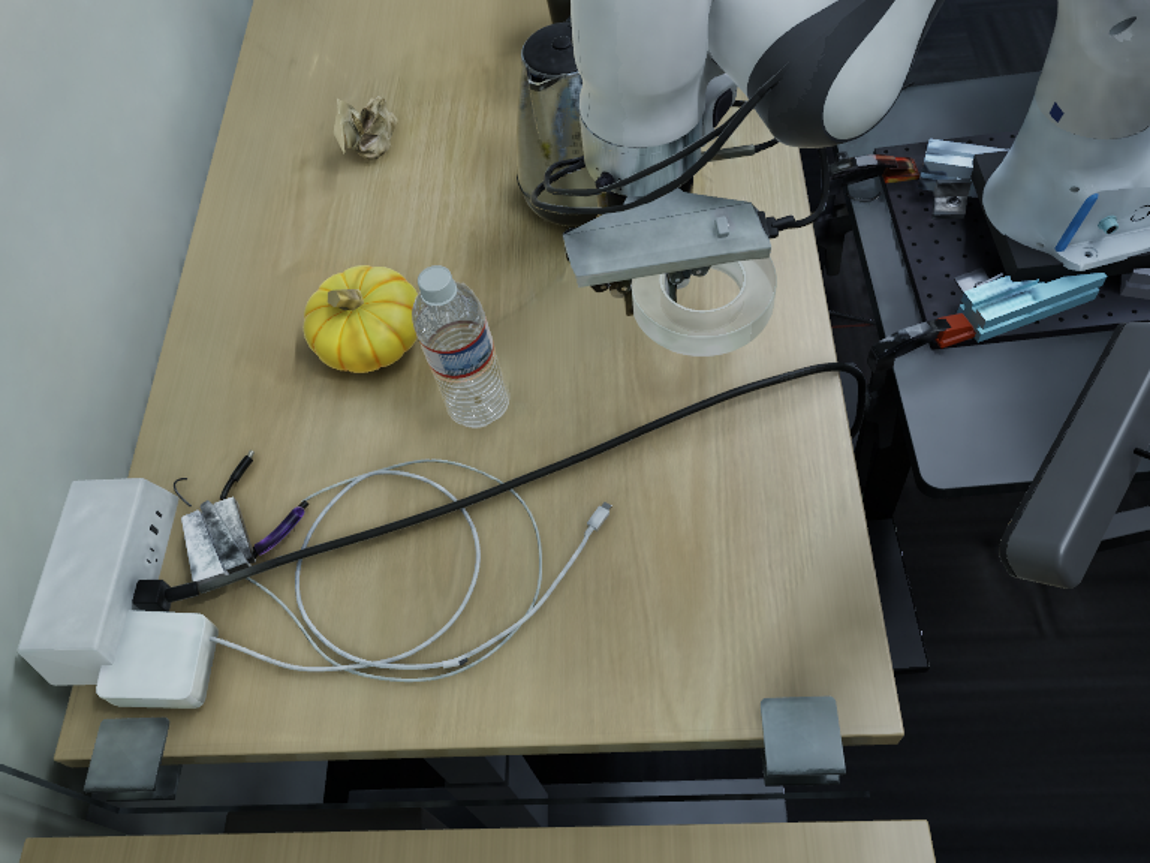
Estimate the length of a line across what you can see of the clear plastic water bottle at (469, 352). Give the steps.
Physical size: about 6.0 cm
Endpoints: (429, 366), (493, 345)
Apparent size = sqrt((493 - 429)^2 + (366 - 345)^2) = 67 px
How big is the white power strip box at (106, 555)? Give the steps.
Physical size: about 18.5 cm
Endpoints: (64, 684), (132, 478)
Apparent size = sqrt((132 - 64)^2 + (684 - 478)^2) = 217 px
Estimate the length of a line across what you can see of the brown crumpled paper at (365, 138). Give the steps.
Physical size: about 5.9 cm
Endpoints: (365, 106), (365, 158)
Apparent size = 158 - 106 = 52 px
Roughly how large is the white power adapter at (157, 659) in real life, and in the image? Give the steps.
Physical size: about 7.8 cm
Endpoints: (115, 657), (212, 662)
Apparent size = sqrt((212 - 115)^2 + (662 - 657)^2) = 97 px
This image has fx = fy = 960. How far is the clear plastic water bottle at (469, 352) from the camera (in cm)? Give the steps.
Depth = focal length * physical size / apparent size = 960 * 6.0 / 67 = 86.0 cm
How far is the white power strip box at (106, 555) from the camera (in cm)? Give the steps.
Depth = focal length * physical size / apparent size = 960 * 18.5 / 217 = 81.8 cm
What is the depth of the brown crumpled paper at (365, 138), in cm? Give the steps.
Depth = focal length * physical size / apparent size = 960 * 5.9 / 52 = 108.9 cm
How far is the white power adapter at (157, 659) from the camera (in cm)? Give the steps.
Depth = focal length * physical size / apparent size = 960 * 7.8 / 97 = 77.2 cm
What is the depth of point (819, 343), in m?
0.95
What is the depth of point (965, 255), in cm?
109.0
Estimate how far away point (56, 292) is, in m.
0.94
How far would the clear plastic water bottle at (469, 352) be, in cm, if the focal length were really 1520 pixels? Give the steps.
Depth = focal length * physical size / apparent size = 1520 * 6.0 / 67 = 136.1 cm
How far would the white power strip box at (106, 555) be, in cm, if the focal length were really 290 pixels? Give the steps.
Depth = focal length * physical size / apparent size = 290 * 18.5 / 217 = 24.7 cm
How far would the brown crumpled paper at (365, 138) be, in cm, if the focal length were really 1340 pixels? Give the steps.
Depth = focal length * physical size / apparent size = 1340 * 5.9 / 52 = 152.0 cm
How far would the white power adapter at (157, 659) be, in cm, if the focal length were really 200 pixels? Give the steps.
Depth = focal length * physical size / apparent size = 200 * 7.8 / 97 = 16.1 cm
